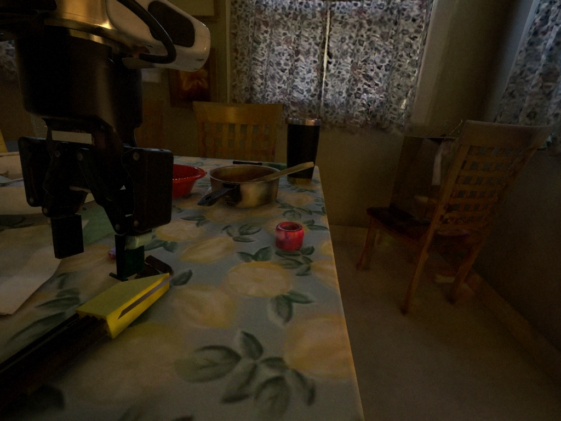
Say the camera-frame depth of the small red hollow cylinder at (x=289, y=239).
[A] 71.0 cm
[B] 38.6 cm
[B]
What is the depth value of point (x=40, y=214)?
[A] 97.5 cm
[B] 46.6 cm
[B]
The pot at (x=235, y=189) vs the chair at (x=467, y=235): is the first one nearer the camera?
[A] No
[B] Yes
[B]
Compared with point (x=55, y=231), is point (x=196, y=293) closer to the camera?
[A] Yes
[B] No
[B]
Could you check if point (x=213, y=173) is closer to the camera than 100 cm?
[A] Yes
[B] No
[A]
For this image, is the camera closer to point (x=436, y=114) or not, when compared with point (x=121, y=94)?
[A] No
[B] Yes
[A]
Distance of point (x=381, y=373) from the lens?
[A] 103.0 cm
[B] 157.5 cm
[A]
